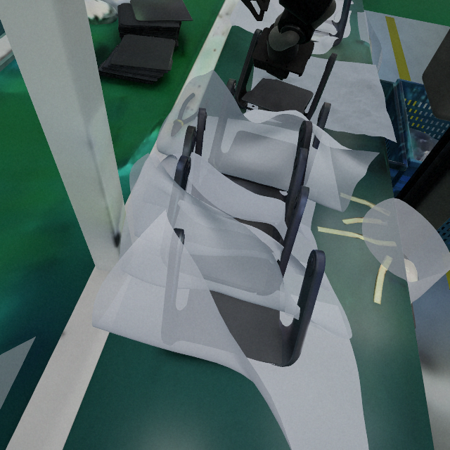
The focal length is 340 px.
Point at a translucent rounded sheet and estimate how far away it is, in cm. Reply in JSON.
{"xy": [389, 226], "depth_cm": 59.6}
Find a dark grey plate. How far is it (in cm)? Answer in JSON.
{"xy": [286, 93], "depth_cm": 78.9}
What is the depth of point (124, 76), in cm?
78.3
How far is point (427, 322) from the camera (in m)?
1.32
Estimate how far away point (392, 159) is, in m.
1.29
